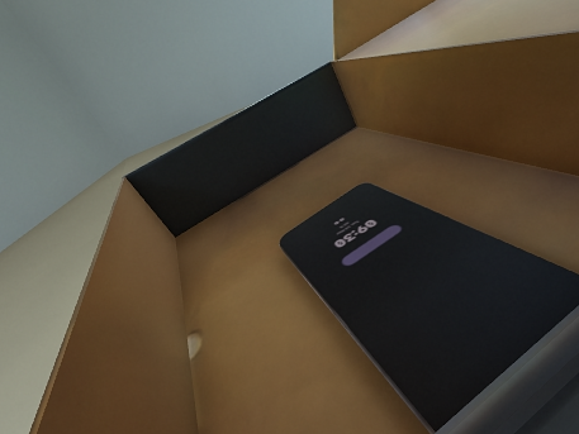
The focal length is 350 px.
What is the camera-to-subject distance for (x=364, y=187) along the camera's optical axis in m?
0.25

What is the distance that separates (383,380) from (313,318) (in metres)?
0.05

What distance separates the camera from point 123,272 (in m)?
0.20

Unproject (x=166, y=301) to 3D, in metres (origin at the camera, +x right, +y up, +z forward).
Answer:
(-0.075, -0.053, 0.232)

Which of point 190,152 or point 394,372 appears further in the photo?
point 190,152

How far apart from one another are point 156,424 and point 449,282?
128mm

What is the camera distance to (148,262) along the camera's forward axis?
0.25 meters

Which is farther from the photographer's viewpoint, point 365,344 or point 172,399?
point 172,399

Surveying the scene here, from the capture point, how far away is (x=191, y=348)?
215 mm

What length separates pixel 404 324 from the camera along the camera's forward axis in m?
0.14

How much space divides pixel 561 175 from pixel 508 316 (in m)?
0.11

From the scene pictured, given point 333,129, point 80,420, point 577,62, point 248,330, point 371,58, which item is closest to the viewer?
point 80,420

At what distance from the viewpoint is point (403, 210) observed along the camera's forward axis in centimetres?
20.2

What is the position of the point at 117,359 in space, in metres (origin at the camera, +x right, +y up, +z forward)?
(-0.064, -0.054, 0.144)

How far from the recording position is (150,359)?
0.547 ft

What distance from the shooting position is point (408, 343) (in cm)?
13.3

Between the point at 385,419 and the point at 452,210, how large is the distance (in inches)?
4.83

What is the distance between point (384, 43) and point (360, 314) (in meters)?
0.26

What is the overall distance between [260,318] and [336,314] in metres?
0.06

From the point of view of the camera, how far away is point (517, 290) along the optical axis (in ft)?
0.41

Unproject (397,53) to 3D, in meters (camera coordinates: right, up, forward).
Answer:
(0.081, 0.122, 0.252)

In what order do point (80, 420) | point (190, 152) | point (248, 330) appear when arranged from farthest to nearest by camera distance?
1. point (190, 152)
2. point (248, 330)
3. point (80, 420)

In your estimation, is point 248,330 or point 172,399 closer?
point 172,399
